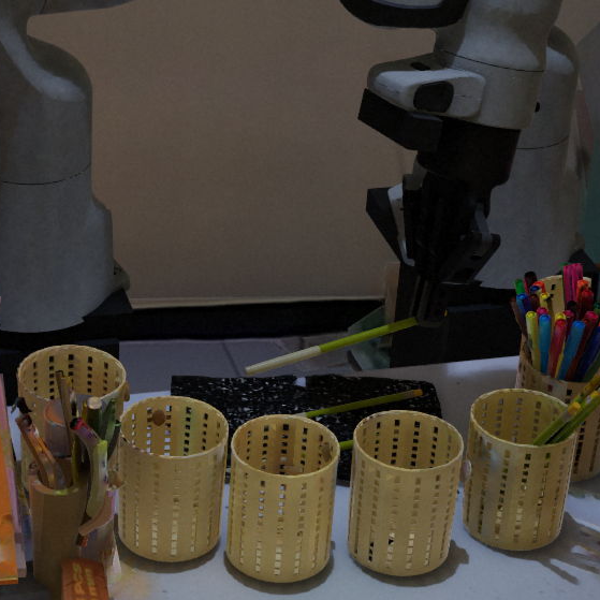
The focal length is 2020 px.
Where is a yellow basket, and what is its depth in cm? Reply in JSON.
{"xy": [174, 487], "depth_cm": 151.6}
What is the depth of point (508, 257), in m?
1.911
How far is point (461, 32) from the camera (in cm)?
153.8
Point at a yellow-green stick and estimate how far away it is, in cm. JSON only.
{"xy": [259, 366], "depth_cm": 158.7}
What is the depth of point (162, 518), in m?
1.531
